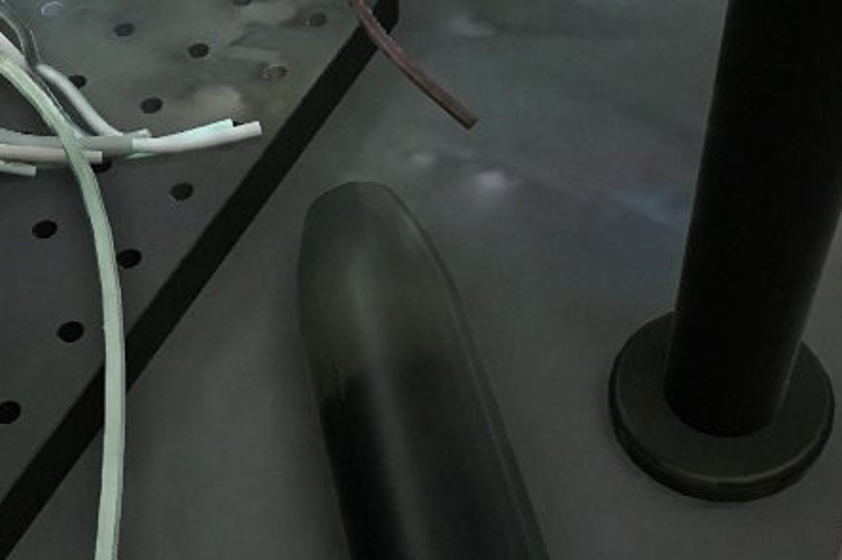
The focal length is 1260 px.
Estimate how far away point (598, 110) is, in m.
0.363
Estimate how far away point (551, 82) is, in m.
0.371
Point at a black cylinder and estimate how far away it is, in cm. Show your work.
Location: (386, 413)
Edges: (331, 477), (503, 419)
Span in pixels = sqrt((503 - 331)^2 + (477 - 419)^2) = 182 px
Real span ≈ 3.7 cm
Depth = focal length * real span / span in pixels = 1260 * 3.7 / 182 = 25.6 cm
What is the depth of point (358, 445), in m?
0.254
